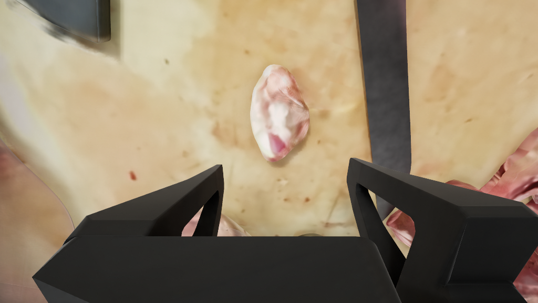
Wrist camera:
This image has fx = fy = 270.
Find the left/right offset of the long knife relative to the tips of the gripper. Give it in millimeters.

From here, 72 mm to the right.

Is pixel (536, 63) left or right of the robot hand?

Easy: right.

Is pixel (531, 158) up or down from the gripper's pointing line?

The gripper should go down.

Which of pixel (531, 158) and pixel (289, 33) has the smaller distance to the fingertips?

Go with pixel (289, 33).

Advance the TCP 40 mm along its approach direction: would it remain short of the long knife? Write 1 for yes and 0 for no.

1

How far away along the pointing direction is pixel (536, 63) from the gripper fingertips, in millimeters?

Around 59 mm to go.

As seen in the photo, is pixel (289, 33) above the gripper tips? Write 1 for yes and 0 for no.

1.

